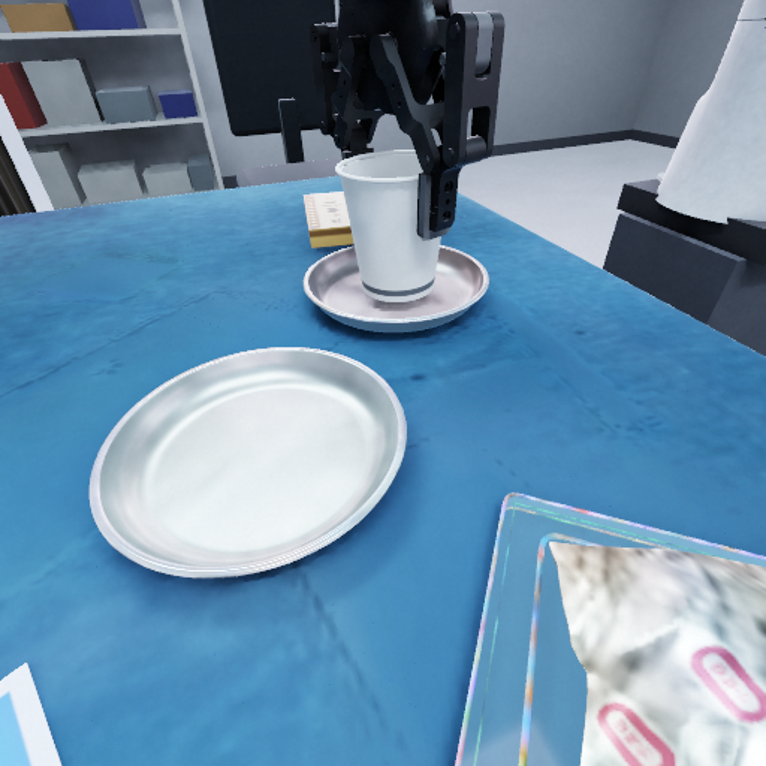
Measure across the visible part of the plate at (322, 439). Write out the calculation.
True span ≈ 13.3 cm
Edge pixels: (95, 523), (399, 402)
Apparent span = sqrt((399 - 95)^2 + (523 - 402)^2) = 327 px
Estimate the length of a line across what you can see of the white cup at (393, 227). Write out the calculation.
True span ≈ 10.5 cm
Edge pixels: (376, 152), (410, 300)
Apparent span = sqrt((410 - 376)^2 + (300 - 152)^2) = 152 px
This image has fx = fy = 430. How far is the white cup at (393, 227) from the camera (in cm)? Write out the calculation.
Depth = focal length * true span / apparent span = 430 * 10.5 / 152 = 29.7 cm
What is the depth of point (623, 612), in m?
0.109
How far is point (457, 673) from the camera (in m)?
0.136
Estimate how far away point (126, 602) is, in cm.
15.6
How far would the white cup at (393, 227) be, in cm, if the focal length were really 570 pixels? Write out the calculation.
Depth = focal length * true span / apparent span = 570 * 10.5 / 152 = 39.4 cm
